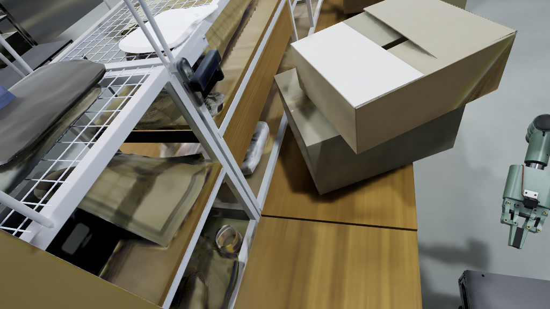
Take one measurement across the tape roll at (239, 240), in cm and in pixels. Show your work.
Actual span ~ 8.2 cm
Edges: (219, 249), (237, 231)
Span in pixels = sqrt((237 - 219)**2 + (249 - 231)**2) = 25 px
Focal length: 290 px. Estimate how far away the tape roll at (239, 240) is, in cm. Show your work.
Distance from the camera = focal length * actual span / span in pixels = 290 * 8.2 / 25 = 95.1 cm
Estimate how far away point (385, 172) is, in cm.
105.1
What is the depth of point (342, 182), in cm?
102.8
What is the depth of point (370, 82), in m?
0.698
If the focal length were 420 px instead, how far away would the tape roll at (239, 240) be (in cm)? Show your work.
Distance from the camera = focal length * actual span / span in pixels = 420 * 8.2 / 25 = 137.8 cm
